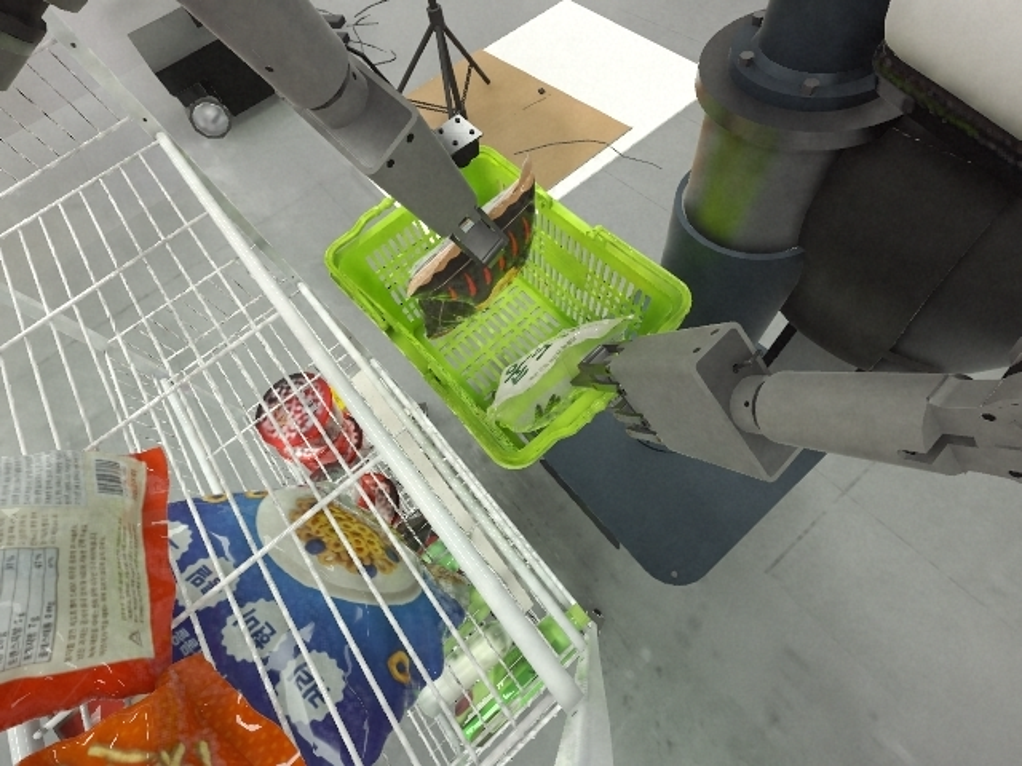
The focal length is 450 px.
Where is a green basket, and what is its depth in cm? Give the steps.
Position in the image: (414, 348)
Edge pixels: (417, 370), (584, 222)
Apparent span = sqrt((584 - 417)^2 + (370 - 222)^2) = 223 px
Actual span ≈ 25.1 cm
Distance from the camera = focal length * actual span / apparent span = 450 * 25.1 / 223 = 50.7 cm
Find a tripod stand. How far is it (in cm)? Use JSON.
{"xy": [435, 18], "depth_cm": 151.5}
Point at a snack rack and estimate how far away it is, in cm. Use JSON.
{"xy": [591, 709], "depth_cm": 19.3}
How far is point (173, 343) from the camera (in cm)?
159.1
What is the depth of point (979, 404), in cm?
15.6
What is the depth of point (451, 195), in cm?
29.4
